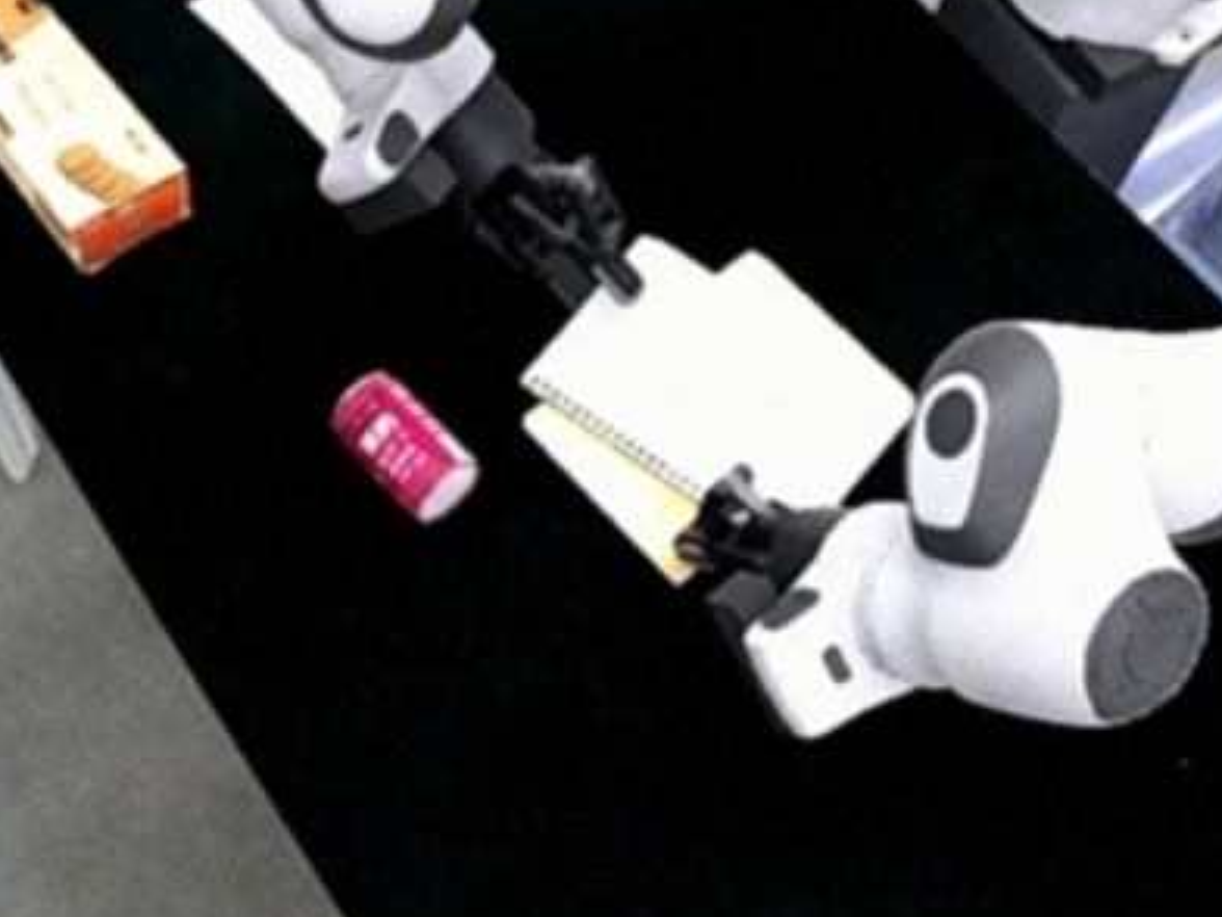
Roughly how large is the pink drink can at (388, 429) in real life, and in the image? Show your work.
Actual size ≈ 9.8 cm
Endpoints: (351, 389), (458, 503)
Size in the image = √((458 − 351)² + (503 − 389)²) = 156 px
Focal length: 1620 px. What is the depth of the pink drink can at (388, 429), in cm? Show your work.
Distance = focal length × actual size ÷ size in the image = 1620 × 9.8 ÷ 156 = 101.8 cm
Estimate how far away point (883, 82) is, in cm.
116.9
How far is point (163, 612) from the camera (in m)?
1.000
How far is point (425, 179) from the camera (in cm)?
94.0
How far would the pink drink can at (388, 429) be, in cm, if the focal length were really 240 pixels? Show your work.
Distance = focal length × actual size ÷ size in the image = 240 × 9.8 ÷ 156 = 15.1 cm
